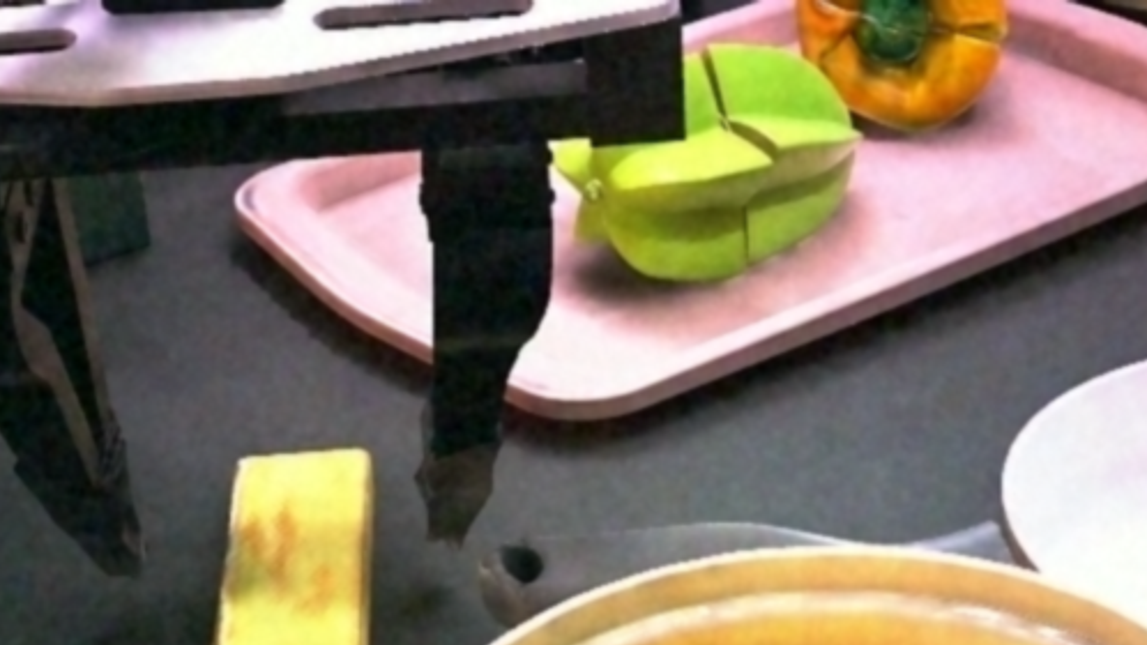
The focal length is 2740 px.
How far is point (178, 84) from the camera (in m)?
0.409
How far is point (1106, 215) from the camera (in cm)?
60.2
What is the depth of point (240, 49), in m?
0.415
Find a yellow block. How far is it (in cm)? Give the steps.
Position in the image: (289, 544)
Endpoints: (221, 581), (370, 586)
Apparent span = sqrt((370 - 221)**2 + (586 - 581)**2) = 149 px
Real span ~ 2.7 cm
Depth = focal length * real span / apparent span = 2740 * 2.7 / 149 = 49.7 cm
